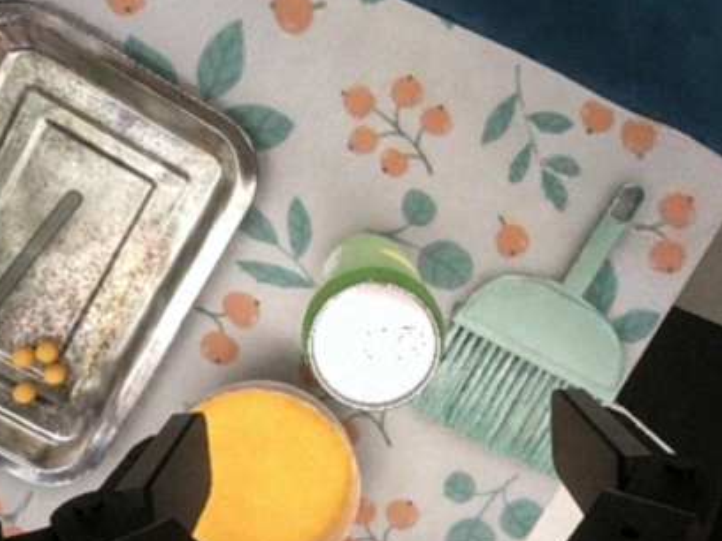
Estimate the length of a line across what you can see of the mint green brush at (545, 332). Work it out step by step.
Actual size ≈ 18.6 cm
Edges: (486, 445), (626, 182)
Size in pixels = √((626 − 486)² + (445 − 182)²) = 298 px
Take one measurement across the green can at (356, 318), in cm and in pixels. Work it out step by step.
Actual size ≈ 5.4 cm
Edges: (309, 302), (443, 348)
Size in pixels = √((443 − 309)² + (348 − 302)²) = 142 px
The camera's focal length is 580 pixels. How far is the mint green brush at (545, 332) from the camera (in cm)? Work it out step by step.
Distance from the camera = focal length × actual size ÷ size in pixels = 580 × 18.6 ÷ 298 = 36.2 cm
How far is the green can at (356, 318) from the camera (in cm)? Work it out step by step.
Distance from the camera = focal length × actual size ÷ size in pixels = 580 × 5.4 ÷ 142 = 22.1 cm
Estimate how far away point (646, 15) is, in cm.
34.8
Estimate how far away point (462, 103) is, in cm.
35.0
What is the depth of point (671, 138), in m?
0.355
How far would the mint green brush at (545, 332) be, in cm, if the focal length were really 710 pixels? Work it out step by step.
Distance from the camera = focal length × actual size ÷ size in pixels = 710 × 18.6 ÷ 298 = 44.3 cm
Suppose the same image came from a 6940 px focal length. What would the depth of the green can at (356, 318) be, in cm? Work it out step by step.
Distance from the camera = focal length × actual size ÷ size in pixels = 6940 × 5.4 ÷ 142 = 263.9 cm
